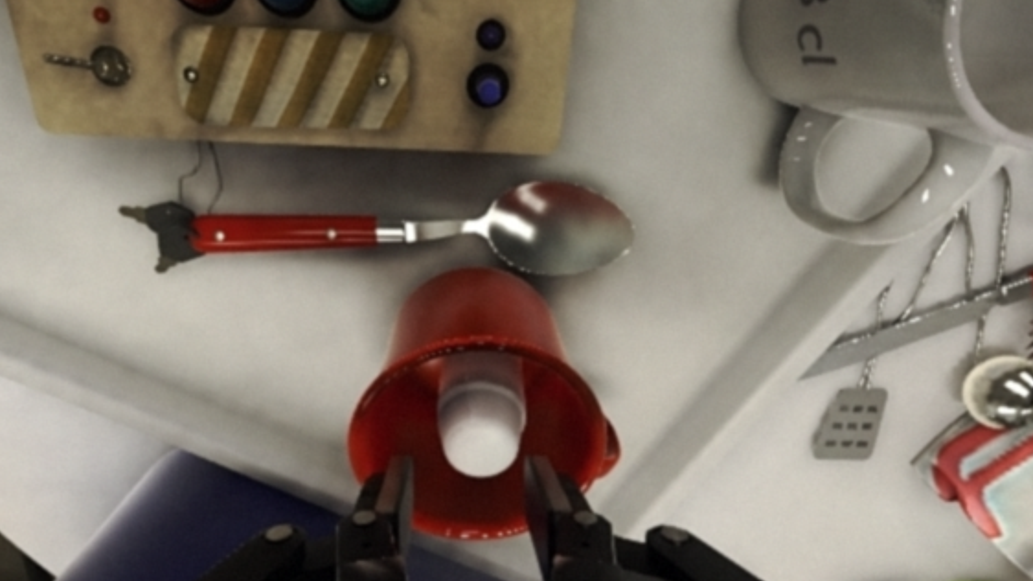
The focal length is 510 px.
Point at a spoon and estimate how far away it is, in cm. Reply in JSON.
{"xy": [590, 221], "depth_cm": 21.4}
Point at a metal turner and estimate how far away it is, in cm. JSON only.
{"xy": [859, 434], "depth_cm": 27.4}
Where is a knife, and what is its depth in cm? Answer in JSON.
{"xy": [1026, 287], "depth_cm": 23.7}
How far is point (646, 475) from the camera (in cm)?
27.5
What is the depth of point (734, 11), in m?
0.199
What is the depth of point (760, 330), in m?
0.246
